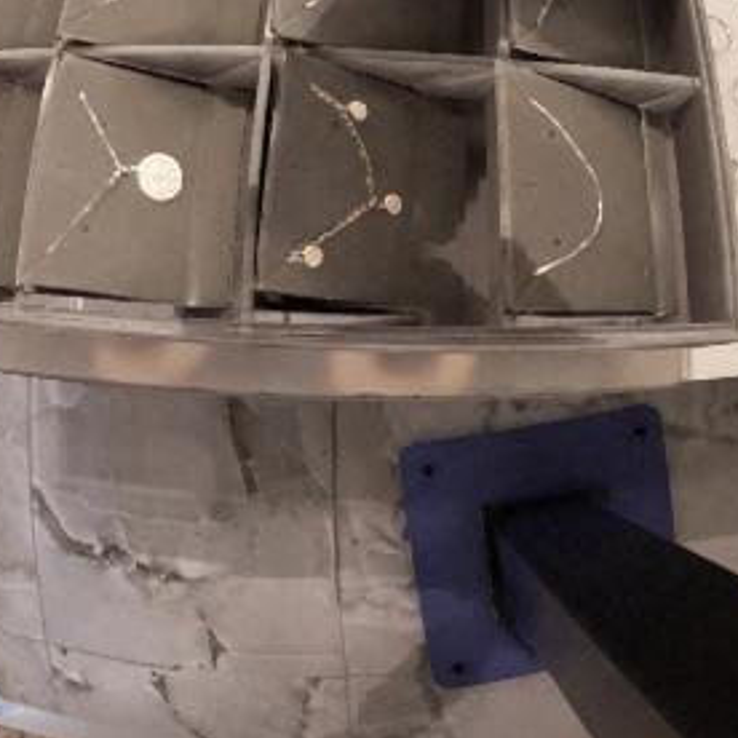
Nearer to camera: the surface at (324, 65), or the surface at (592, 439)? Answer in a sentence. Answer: The nearer one is the surface at (324, 65).
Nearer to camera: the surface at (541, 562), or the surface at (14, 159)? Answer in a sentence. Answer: The nearer one is the surface at (14, 159).
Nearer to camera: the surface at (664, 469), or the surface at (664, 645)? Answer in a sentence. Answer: The nearer one is the surface at (664, 645).
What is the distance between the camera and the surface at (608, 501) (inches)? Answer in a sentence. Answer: Its depth is about 37.0 inches.
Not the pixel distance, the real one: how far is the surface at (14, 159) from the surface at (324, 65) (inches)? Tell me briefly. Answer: Roughly 4.0 inches.
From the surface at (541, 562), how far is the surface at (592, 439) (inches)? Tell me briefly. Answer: approx 12.2 inches
